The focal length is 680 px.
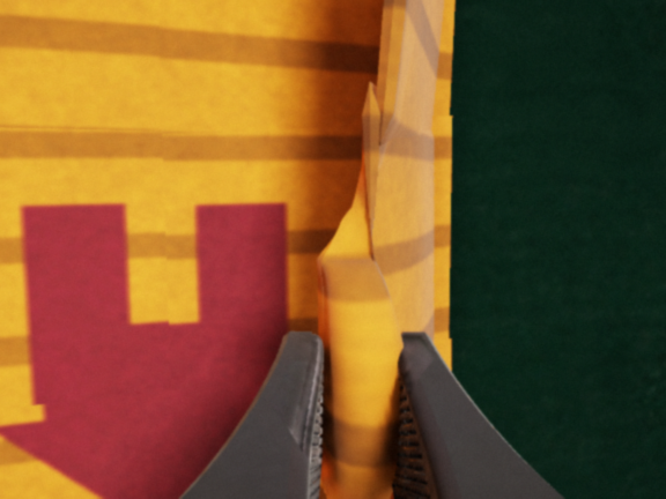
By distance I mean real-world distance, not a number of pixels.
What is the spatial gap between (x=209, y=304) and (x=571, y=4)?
0.480ft

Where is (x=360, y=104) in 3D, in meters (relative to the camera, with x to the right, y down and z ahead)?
(0.008, -0.041, 0.193)

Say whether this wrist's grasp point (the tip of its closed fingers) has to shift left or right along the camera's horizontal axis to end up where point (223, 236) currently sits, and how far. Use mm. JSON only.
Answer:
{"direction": "left", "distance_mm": 34}

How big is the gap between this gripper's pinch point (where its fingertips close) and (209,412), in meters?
0.080

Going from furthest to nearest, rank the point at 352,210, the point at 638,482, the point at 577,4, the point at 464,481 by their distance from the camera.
the point at 638,482 → the point at 577,4 → the point at 352,210 → the point at 464,481

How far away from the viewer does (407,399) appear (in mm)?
101

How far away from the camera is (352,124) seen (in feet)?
0.634

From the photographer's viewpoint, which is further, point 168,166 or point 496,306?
point 496,306

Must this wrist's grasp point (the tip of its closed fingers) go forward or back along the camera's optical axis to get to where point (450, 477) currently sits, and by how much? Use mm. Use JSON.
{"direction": "back", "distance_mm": 43}

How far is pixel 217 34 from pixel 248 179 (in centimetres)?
3.9

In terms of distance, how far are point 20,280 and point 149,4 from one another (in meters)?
0.077

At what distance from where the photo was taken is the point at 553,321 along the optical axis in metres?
0.228

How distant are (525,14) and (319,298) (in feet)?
0.442

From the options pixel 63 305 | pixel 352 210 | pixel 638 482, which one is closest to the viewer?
pixel 352 210

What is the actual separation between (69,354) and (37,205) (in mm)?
39

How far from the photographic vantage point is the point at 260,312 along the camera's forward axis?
19.1 cm

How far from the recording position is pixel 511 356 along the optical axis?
225mm

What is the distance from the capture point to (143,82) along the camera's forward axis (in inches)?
6.90

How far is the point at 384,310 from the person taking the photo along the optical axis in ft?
0.371

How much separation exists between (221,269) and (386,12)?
0.090 metres

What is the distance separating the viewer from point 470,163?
0.212m

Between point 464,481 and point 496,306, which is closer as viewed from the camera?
point 464,481

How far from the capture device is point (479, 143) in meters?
0.212

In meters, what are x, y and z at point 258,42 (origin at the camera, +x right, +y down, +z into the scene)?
(-0.020, -0.056, 0.183)

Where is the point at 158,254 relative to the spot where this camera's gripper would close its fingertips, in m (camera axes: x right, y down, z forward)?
(-0.051, -0.021, 0.057)

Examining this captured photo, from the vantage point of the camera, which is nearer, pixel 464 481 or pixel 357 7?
pixel 464 481

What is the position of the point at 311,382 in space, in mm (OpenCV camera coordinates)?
(-3, 20, 102)
